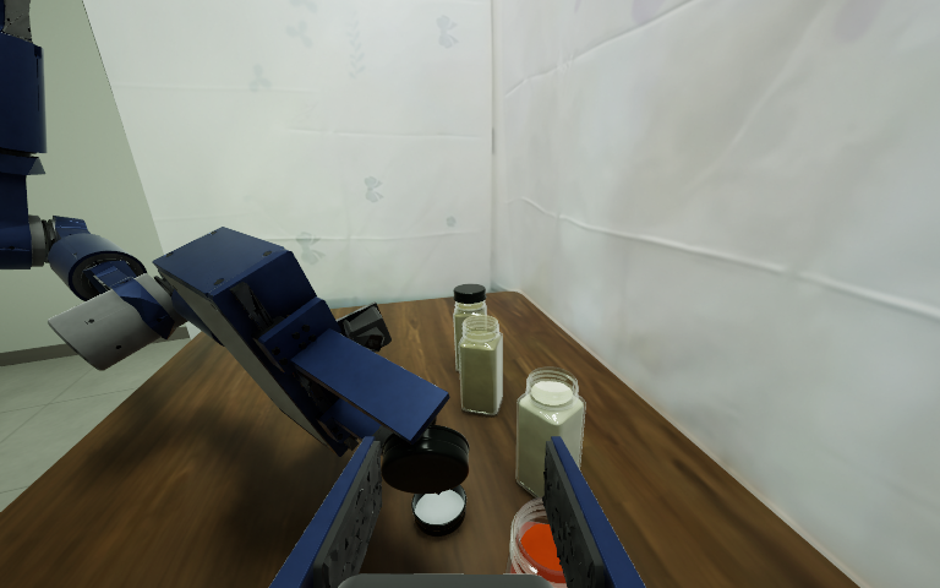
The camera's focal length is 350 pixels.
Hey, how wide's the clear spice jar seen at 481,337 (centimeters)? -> 4.7 centimeters
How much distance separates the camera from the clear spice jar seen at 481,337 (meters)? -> 0.349 meters
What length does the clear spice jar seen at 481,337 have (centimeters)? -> 10.6 centimeters
